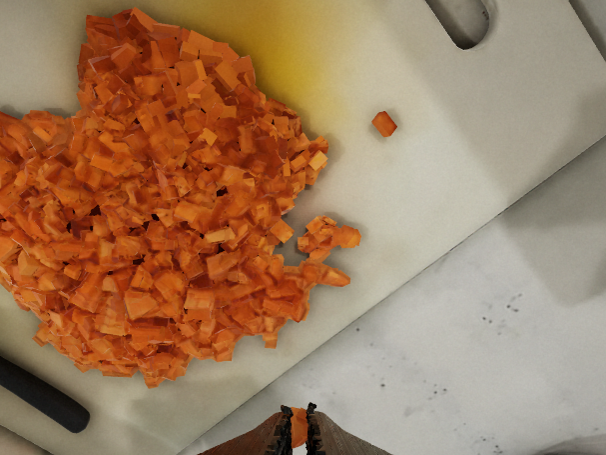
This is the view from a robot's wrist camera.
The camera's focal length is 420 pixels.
Input: How far away does the spot at [182, 192] sit from the point where this was shot? Report lengths in cm.
Output: about 20.3 cm
Input: Does the camera see the spot at [282, 351] at a greater distance than the spot at [108, 322]? Answer yes or no.
Output: yes
Input: Length of the straight line joining the spot at [403, 124] and the black handled kitchen knife at [50, 399]? Report lengths in cm.
Output: about 29.3 cm
Input: how far away is the black handled kitchen knife at [50, 399] from the camera in this shot
Report lengths in cm.
Output: about 29.2 cm
Input: checking depth order, the spot at [76, 377] or the spot at [550, 138] nearer the camera?
Output: the spot at [550, 138]
Input: depth check: the spot at [394, 358] beyond the spot at [403, 124]? Answer yes or no.
Output: yes
